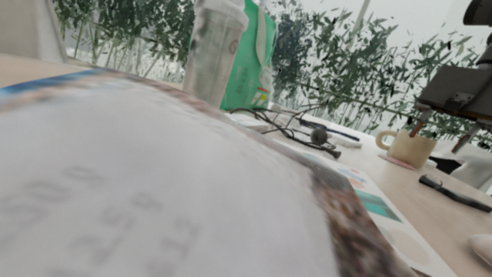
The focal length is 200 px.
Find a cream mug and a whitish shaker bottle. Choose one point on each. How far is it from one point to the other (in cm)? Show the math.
Cream mug: pixel (410, 155), depth ≈ 55.0 cm
Whitish shaker bottle: pixel (199, 75), depth ≈ 32.7 cm
Difference in the image plane ≈ 55.7 cm
Depth difference = 55.0 - 32.7 = 22.3 cm
Total distance = sqrt(difference in the image plane^2 + depth difference^2) = sqrt(55.7^2 + 22.3^2) = 60.0 cm
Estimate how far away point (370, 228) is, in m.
0.130
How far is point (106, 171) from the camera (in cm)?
7.4
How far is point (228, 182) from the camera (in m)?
0.100
